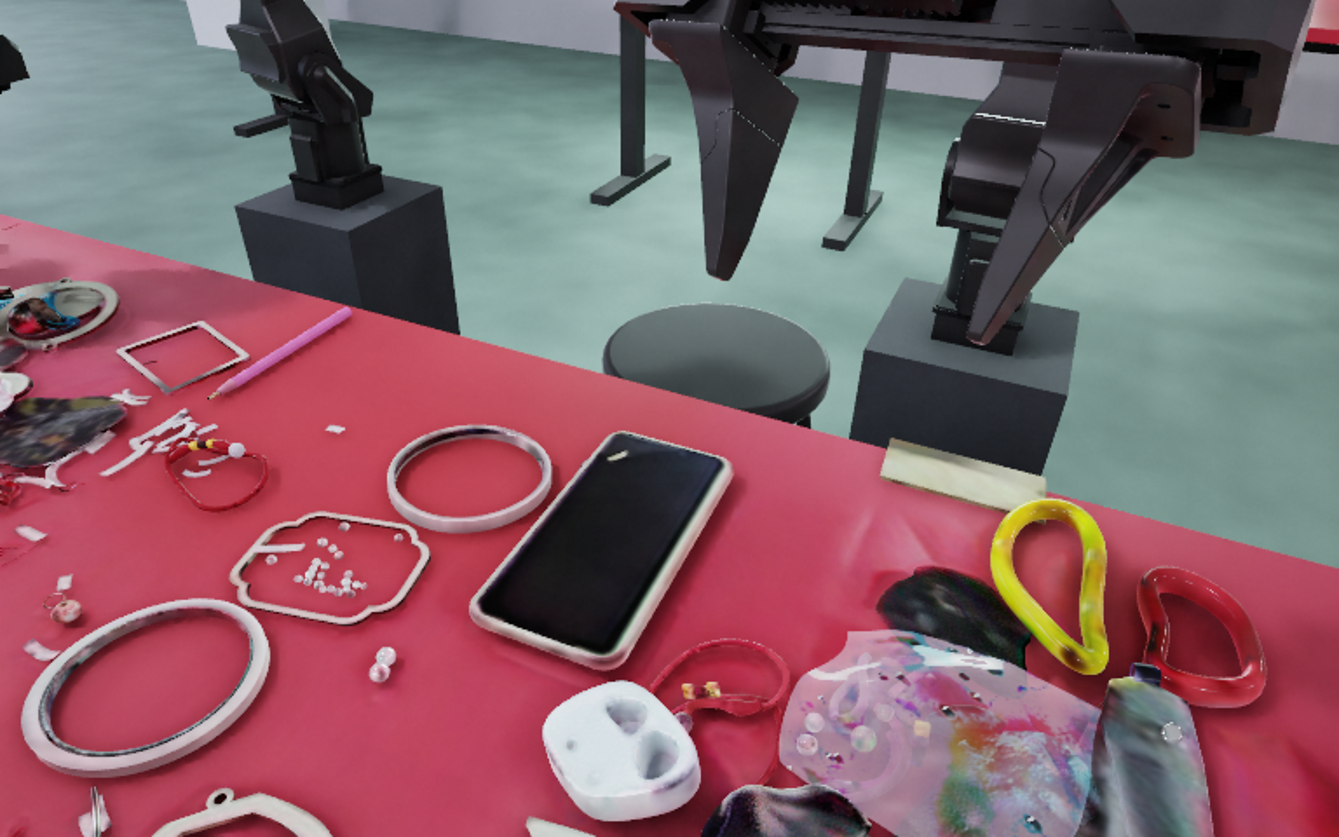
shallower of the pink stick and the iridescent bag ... The iridescent bag
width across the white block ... 4.9 centimeters
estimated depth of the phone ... 47.3 centimeters
